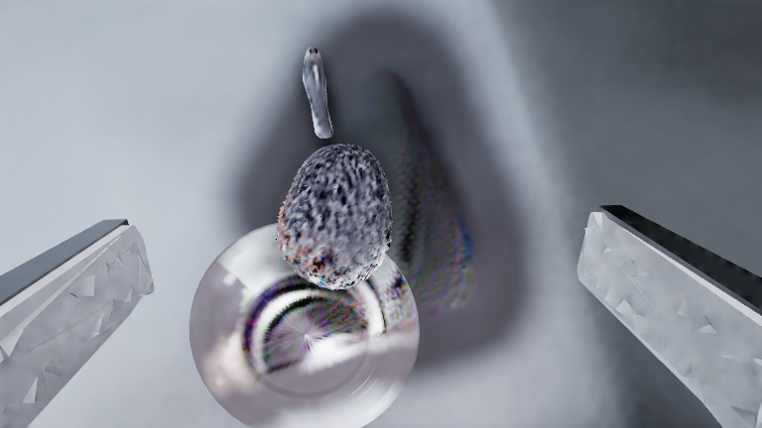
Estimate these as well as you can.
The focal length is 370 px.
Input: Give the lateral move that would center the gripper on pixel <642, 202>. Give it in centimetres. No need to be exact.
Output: 11 centimetres to the right
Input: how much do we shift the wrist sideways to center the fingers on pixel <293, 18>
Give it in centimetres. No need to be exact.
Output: 4 centimetres to the left
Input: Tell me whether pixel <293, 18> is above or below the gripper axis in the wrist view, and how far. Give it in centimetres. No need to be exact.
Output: 6 centimetres up
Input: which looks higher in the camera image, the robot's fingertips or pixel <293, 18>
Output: pixel <293, 18>
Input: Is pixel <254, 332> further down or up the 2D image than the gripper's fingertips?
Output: down
